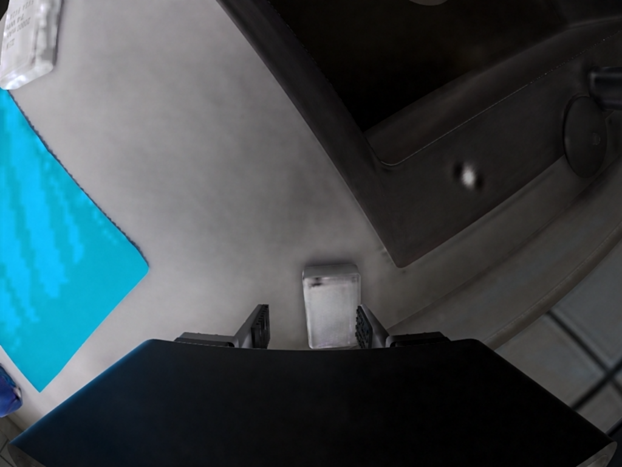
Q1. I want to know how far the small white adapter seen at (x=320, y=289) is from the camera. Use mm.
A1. 201 millimetres.

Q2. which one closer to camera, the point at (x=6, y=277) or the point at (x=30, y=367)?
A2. The point at (x=6, y=277).

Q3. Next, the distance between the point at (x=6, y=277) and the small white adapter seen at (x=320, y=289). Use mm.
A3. 400 millimetres.

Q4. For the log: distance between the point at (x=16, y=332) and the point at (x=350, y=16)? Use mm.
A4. 657 millimetres.

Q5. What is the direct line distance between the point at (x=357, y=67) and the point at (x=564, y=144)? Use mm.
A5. 258 millimetres.

